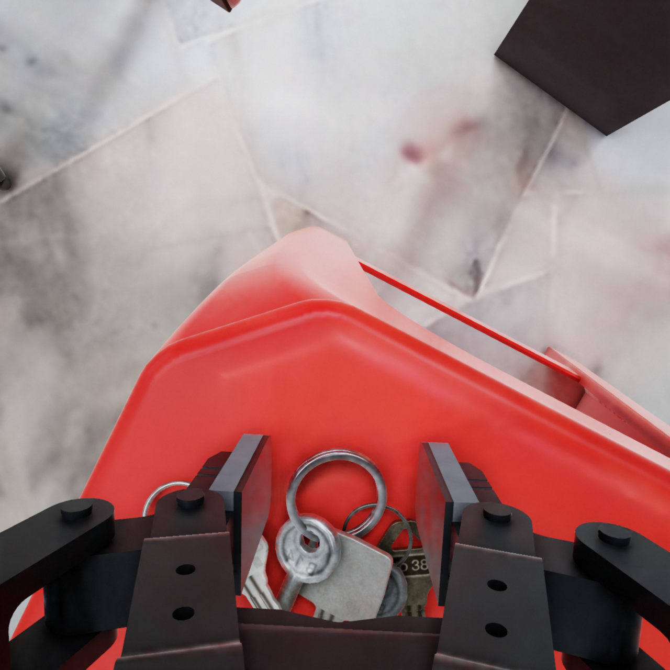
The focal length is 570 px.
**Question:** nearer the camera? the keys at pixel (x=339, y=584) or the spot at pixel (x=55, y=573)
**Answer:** spot at pixel (x=55, y=573)

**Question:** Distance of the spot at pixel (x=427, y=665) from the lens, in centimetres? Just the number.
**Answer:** 6.7

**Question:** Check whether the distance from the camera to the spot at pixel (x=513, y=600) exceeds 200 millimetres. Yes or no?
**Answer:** no

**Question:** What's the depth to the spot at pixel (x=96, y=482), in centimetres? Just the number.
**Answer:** 16.3

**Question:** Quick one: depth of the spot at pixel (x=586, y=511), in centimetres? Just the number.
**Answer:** 16.0

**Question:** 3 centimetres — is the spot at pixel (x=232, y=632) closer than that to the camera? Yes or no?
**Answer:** no

